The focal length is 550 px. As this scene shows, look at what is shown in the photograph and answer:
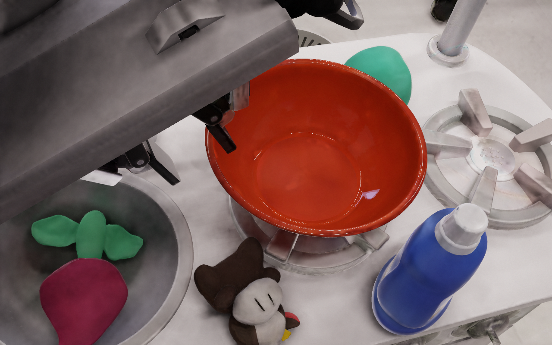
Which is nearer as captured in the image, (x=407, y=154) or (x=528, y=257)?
(x=407, y=154)

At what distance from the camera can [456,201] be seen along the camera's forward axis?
45.3 cm

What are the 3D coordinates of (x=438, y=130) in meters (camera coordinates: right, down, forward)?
(0.149, -0.038, 0.502)

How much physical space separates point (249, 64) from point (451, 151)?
1.116ft

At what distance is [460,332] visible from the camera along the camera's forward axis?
46.1 centimetres

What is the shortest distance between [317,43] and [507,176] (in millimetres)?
795

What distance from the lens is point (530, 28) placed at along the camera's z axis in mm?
1321

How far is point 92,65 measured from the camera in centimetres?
17.3

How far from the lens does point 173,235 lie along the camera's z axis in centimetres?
43.3

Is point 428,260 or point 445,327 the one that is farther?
point 445,327

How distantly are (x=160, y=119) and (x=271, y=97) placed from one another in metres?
0.27

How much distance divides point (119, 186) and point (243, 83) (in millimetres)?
290

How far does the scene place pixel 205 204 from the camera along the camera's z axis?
1.444ft

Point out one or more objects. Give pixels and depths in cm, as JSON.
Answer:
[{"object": "blue detergent bottle", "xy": [405, 283], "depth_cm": 34.3}, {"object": "oven knob", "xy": [481, 330], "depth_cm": 44.8}, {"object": "pink plush radish", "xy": [89, 300], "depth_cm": 40.1}]

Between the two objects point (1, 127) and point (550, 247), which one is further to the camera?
point (550, 247)

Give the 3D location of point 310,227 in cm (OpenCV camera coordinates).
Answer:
(2.5, 4.0, 40.1)

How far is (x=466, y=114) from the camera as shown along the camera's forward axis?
0.51 meters

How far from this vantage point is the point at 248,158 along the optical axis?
16.98 inches
